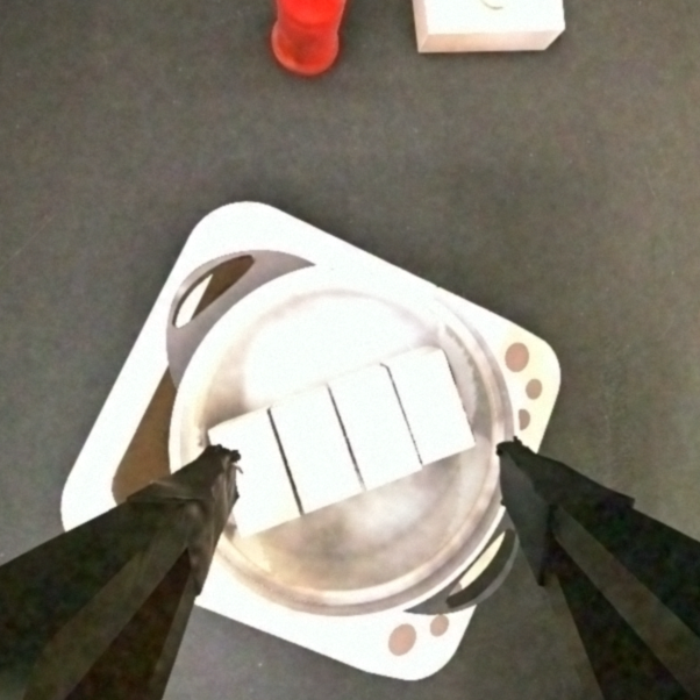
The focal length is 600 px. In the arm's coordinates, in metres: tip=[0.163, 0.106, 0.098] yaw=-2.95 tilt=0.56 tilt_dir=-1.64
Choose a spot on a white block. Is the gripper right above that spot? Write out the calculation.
White block: at (312, 442)
Spot straight below the gripper: (341, 427)
Offset right in the picture ≈ -0.010 m
Offset up in the picture ≈ -0.004 m
Picture right, in the arm's axes = (cos(yaw), sin(yaw)) = (cos(-2.95), sin(-2.95)) = (-0.982, -0.190)
Picture up, in the arm's axes = (-sin(yaw), cos(yaw)) = (0.190, -0.982)
Move = offset right × picture right + offset up × picture up = -0.010 × (-0.982, -0.190) + (-0.004) × (0.190, -0.982) = (0.009, 0.006) m
Target = tip + move = (0.163, 0.106) + (0.009, 0.006) = (0.172, 0.112) m
Length of the move = √(0.009² + 0.006²) = 0.011 m
Lined up (within 0.02 m)? 0.011 < 0.02, so yes
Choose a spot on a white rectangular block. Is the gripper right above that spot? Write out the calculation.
White rectangular block: at (490, 13)
Spot straight below the gripper: (341, 427)
Offset right in the picture ≈ 0.078 m
Offset up in the picture ≈ 0.187 m
Picture right, in the arm's axes = (cos(yaw), sin(yaw)) = (cos(-2.95), sin(-2.95)) = (-0.982, -0.190)
Picture up, in the arm's axes = (-sin(yaw), cos(yaw)) = (0.190, -0.982)
Move = offset right × picture right + offset up × picture up = 0.078 × (-0.982, -0.190) + 0.187 × (0.190, -0.982) = (-0.041, -0.198) m
Target = tip + move = (0.163, 0.106) + (-0.041, -0.198) = (0.122, -0.092) m
Length of the move = √((-0.041)² + (-0.198)²) = 0.202 m
Lined up (within 0.02 m)? 0.202 ≥ 0.02, so no
